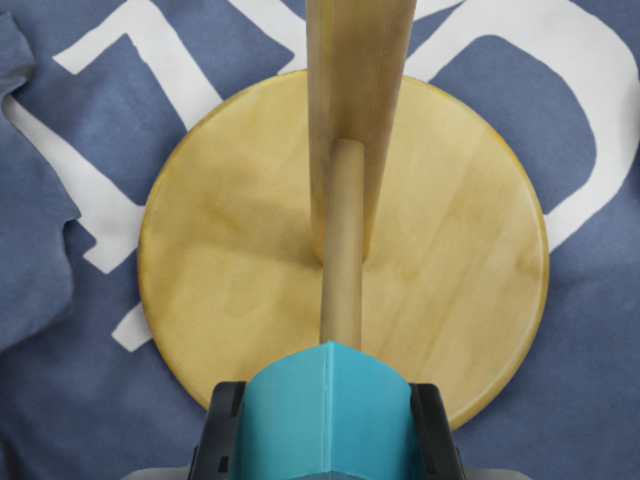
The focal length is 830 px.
lens-to-teal clip at <316, 404> distance - 13.5 centimetres.
the surface at <424, 217> distance from viewpoint - 33.2 centimetres.
camera-to-surface at <261, 254> distance - 32.8 centimetres.
